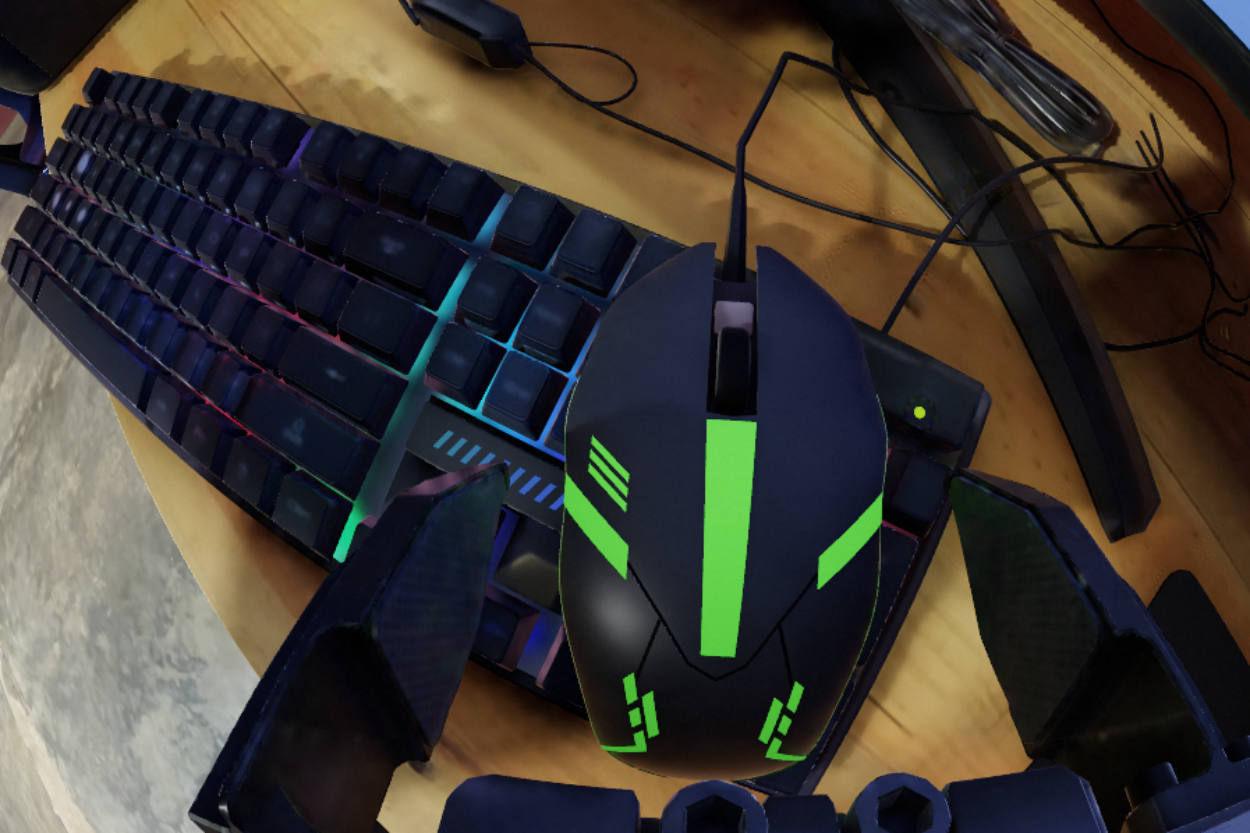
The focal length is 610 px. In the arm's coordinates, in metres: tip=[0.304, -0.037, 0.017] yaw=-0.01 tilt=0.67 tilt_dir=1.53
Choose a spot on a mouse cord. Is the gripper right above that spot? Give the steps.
Mouse cord: pixel (739, 191)
Where the gripper would land: (719, 488)
Gap right in the image ~ 0.002 m
Gap up in the image ~ 0.068 m
Image right, in the arm's axes = (cos(yaw), sin(yaw)) = (cos(-0.01), sin(-0.01)) = (1.000, -0.010)
Image up, in the arm's axes = (-sin(yaw), cos(yaw)) = (0.010, 1.000)
Move = gap right * image right + gap up * image up = 0.002 * (1.000, -0.010) + 0.068 * (0.010, 1.000) = (0.003, 0.068) m
Goal = tip + move = (0.304, -0.037) + (0.003, 0.068) = (0.307, 0.031) m
Length of the move = sqrt(0.003**2 + 0.068**2) = 0.068 m
Lined up (within 0.02 m)? 0.068 >= 0.02, so no
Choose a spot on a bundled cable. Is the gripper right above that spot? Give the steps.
Bundled cable: pixel (1063, 106)
Where the gripper would land: (719, 488)
Gap right in the image ~ 0.129 m
Gap up in the image ~ 0.141 m
Image right, in the arm's axes = (cos(yaw), sin(yaw)) = (cos(-0.01), sin(-0.01)) = (1.000, -0.010)
Image up, in the arm's axes = (-sin(yaw), cos(yaw)) = (0.010, 1.000)
Move = gap right * image right + gap up * image up = 0.129 * (1.000, -0.010) + 0.141 * (0.010, 1.000) = (0.130, 0.140) m
Goal = tip + move = (0.304, -0.037) + (0.130, 0.140) = (0.434, 0.103) m
Length of the move = sqrt(0.130**2 + 0.140**2) = 0.191 m
Lined up (within 0.02 m)? 0.191 >= 0.02, so no
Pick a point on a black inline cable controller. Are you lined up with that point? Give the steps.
Black inline cable controller: pixel (436, 14)
Where the gripper would land: (719, 488)
Gap right in the image ~ -0.106 m
Gap up in the image ~ 0.171 m
Image right, in the arm's axes = (cos(yaw), sin(yaw)) = (cos(-0.01), sin(-0.01)) = (1.000, -0.010)
Image up, in the arm's axes = (-sin(yaw), cos(yaw)) = (0.010, 1.000)
Move = gap right * image right + gap up * image up = -0.106 * (1.000, -0.010) + 0.171 * (0.010, 1.000) = (-0.104, 0.172) m
Goal = tip + move = (0.304, -0.037) + (-0.104, 0.172) = (0.200, 0.135) m
Length of the move = sqrt((-0.104)**2 + 0.172**2) = 0.201 m
Lined up (within 0.02 m)? 0.201 >= 0.02, so no
